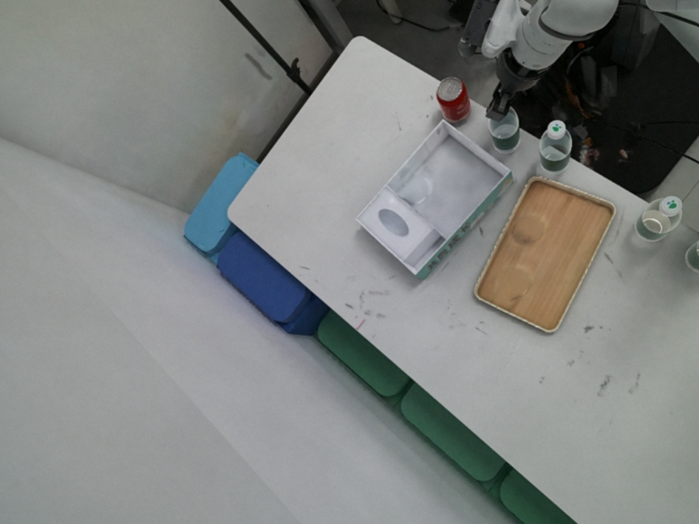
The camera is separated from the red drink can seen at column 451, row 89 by 113 centimetres.
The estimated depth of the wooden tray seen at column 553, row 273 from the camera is 109 centimetres.
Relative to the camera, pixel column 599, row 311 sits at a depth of 105 centimetres.
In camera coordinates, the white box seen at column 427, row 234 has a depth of 113 centimetres.
